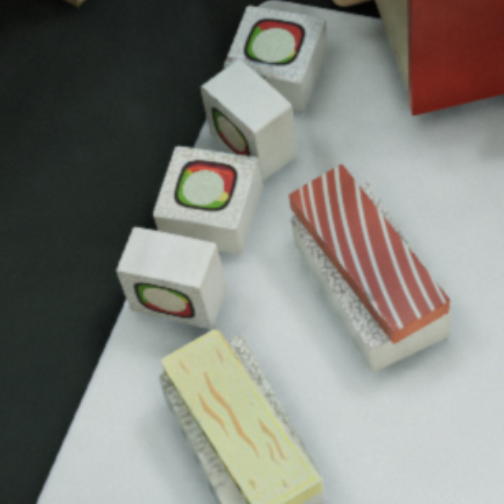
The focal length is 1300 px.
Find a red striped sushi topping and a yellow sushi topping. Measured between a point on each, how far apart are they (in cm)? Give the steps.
Red striped sushi topping: at (361, 224), depth ~ 51.1 cm
Yellow sushi topping: at (216, 397), depth ~ 48.7 cm
Gap across the image ~ 8.9 cm
Depth gap = 51.1 - 48.7 = 2.4 cm
Total distance = sqrt(gap across the image**2 + depth gap**2) = sqrt(8.9**2 + 2.4**2) = 9.2 cm
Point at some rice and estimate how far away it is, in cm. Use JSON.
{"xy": [340, 295], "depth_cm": 51.1}
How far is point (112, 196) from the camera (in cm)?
58.6
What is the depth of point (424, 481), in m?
0.49
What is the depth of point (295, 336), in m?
0.53
